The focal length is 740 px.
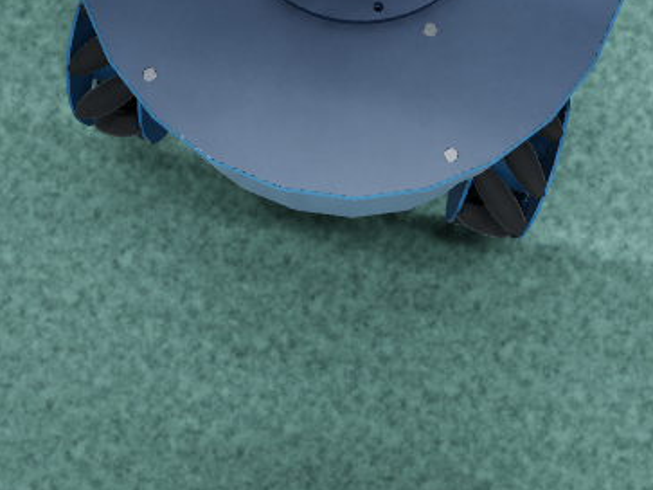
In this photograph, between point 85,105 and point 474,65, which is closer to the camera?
point 474,65

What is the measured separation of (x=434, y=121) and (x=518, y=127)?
0.251 ft

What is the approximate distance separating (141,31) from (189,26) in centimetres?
4.4

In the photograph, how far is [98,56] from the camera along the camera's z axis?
0.756 meters

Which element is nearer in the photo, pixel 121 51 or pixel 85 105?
pixel 121 51

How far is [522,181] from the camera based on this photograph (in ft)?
2.455

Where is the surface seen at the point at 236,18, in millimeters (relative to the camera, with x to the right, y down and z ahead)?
(-81, -204, 678)

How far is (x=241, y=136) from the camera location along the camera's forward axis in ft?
2.213

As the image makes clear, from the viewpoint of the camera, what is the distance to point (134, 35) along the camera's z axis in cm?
68.0

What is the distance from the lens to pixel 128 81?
26.85 inches

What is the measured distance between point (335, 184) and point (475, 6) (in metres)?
0.206

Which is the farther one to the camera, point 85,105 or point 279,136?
point 85,105

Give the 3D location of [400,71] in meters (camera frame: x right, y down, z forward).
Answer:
(0.067, -0.157, 0.673)

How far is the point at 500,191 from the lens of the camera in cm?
75.8

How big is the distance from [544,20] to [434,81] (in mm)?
114

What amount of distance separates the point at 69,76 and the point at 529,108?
462 mm

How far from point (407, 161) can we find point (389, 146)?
0.82 inches

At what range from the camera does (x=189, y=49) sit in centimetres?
67.8

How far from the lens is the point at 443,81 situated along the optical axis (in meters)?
0.672

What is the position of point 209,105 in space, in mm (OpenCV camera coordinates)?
(-105, -126, 676)

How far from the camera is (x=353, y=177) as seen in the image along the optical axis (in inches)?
26.42
